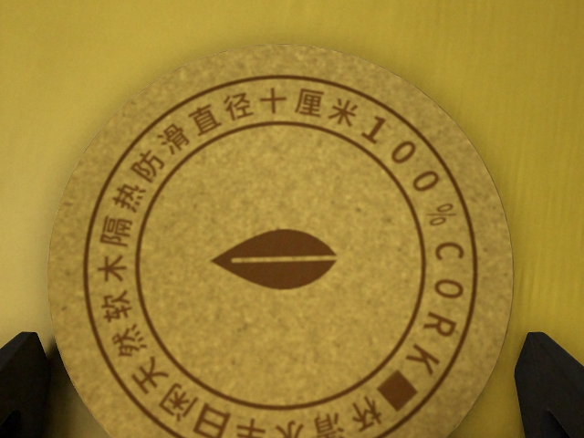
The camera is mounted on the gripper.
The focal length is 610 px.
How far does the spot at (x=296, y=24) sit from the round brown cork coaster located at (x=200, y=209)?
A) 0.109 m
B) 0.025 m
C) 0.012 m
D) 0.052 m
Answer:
D
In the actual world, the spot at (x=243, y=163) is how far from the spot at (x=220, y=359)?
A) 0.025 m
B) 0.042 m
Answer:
B
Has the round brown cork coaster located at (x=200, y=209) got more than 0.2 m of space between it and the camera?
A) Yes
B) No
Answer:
B
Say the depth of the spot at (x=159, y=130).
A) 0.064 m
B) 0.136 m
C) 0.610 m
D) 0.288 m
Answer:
B
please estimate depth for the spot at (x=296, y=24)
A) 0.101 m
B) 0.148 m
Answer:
B
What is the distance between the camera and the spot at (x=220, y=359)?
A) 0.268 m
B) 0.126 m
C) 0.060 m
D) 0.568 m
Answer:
B
